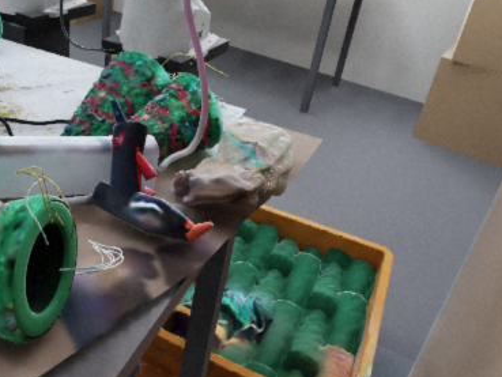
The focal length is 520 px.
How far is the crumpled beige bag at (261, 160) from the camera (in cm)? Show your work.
Actual size ≈ 8.9 cm
Edge pixels: (217, 147), (291, 169)
Size in pixels = sqrt((291 - 217)^2 + (169 - 147)^2) = 77 px
Depth = focal length * actual size / size in pixels = 520 * 8.9 / 77 = 60.1 cm
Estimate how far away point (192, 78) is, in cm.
64.2
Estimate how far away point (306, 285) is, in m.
1.216
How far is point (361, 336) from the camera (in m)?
1.093
